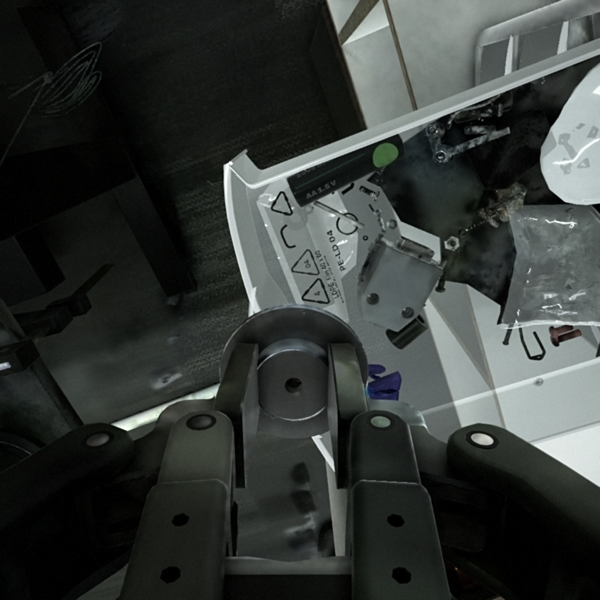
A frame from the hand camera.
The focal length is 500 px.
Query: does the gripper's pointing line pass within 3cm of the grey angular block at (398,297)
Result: No.
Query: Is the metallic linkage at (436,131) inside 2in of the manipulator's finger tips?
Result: No.
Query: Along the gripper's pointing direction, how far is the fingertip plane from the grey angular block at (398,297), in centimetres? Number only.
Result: 7.9
